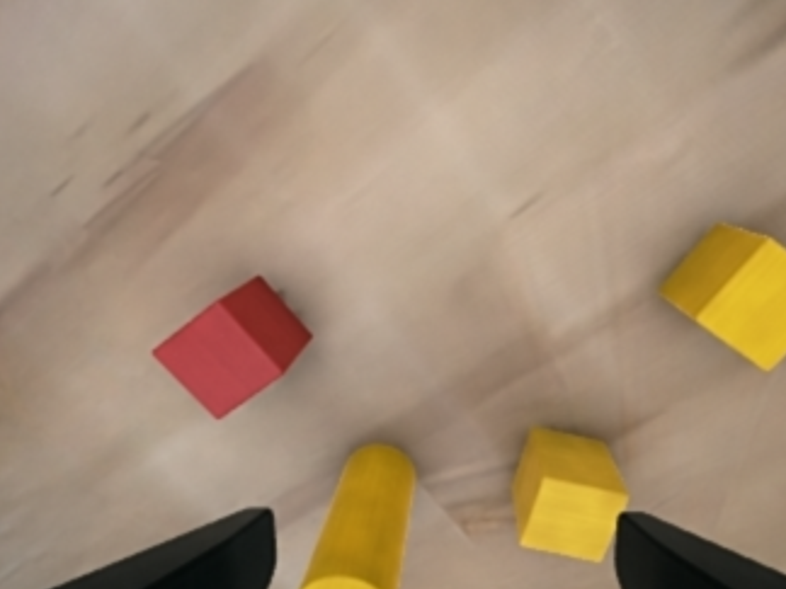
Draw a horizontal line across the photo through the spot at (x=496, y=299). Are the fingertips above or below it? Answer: In the photo, the fingertips are below the spot at (x=496, y=299).
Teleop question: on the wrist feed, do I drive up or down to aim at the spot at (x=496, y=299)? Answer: Up.
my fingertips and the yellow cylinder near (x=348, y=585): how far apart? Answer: Something like 7.7cm.
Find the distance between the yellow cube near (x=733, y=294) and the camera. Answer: About 13.2cm.
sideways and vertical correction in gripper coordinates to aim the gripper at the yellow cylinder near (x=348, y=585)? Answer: You'd move 2.8cm to the left and 5.4cm down.
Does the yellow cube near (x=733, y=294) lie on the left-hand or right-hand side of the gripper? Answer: Right, I think.
